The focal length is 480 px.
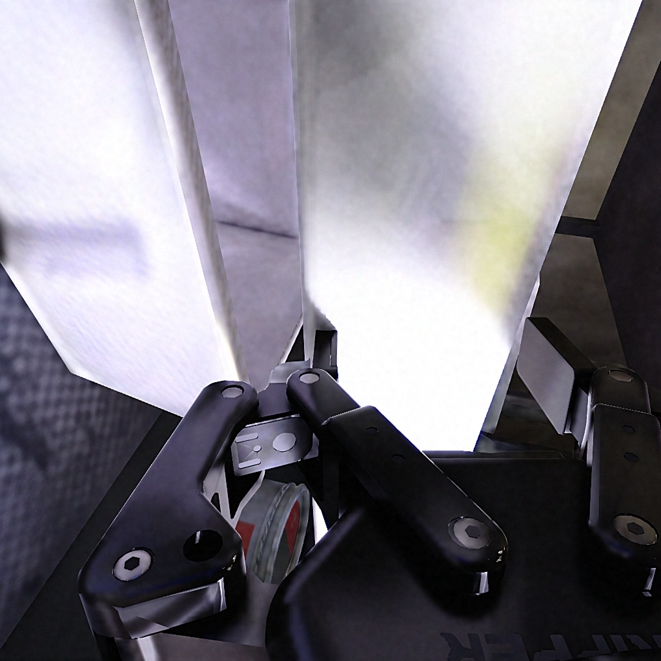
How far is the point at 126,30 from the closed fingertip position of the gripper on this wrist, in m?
0.181

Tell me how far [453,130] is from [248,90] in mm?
454

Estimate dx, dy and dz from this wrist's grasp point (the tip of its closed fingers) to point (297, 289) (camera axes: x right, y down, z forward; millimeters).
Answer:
(-72, -49, 375)

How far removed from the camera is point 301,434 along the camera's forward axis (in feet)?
0.387

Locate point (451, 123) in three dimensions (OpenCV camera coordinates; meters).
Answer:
(0.026, -0.044, 0.103)

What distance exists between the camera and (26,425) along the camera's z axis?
0.448 meters

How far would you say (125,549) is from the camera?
7.3 centimetres

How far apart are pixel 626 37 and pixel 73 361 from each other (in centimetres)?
49.1

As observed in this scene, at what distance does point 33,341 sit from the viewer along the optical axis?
0.439 metres

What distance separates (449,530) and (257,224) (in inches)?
22.68

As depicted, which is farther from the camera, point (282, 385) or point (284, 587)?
point (282, 385)

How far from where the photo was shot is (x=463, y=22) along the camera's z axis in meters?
0.090

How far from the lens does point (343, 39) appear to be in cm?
9.5

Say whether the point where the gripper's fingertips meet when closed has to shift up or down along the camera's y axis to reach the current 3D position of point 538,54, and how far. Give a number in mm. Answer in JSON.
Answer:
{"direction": "up", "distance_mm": 55}

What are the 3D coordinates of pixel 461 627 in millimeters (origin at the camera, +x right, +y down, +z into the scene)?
(18, 40, 65)

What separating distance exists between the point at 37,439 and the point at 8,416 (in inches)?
1.91

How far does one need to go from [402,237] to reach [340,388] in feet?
0.138

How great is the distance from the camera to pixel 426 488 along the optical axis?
0.260 feet

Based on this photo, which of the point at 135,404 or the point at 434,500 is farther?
the point at 135,404

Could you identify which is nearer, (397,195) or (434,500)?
(434,500)

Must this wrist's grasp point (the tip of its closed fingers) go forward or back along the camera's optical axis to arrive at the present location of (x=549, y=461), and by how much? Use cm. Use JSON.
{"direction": "back", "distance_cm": 7.5}

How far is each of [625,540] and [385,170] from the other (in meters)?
0.085

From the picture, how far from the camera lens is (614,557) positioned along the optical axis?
0.225 ft

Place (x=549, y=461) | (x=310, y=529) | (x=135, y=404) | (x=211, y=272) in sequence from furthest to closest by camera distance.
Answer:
(x=310, y=529)
(x=135, y=404)
(x=211, y=272)
(x=549, y=461)

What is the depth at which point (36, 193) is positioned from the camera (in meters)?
0.307

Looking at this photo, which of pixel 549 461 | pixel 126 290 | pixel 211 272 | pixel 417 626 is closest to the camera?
pixel 417 626

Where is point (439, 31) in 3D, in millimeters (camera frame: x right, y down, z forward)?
(21, -57, 92)
